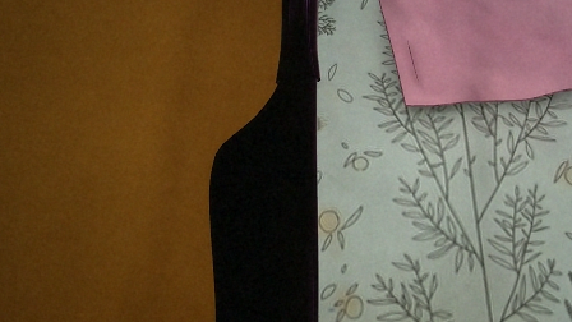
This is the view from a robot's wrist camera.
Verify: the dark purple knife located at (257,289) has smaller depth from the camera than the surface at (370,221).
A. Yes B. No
A. Yes
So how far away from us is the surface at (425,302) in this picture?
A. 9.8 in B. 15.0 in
A. 9.8 in
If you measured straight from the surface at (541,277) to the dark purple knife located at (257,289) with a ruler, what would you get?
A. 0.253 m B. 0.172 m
B. 0.172 m
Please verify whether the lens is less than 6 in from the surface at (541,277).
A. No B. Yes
A. No
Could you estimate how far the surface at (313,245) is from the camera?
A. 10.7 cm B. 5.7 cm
A. 10.7 cm
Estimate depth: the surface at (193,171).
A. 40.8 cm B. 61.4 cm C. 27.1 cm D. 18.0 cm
C. 27.1 cm
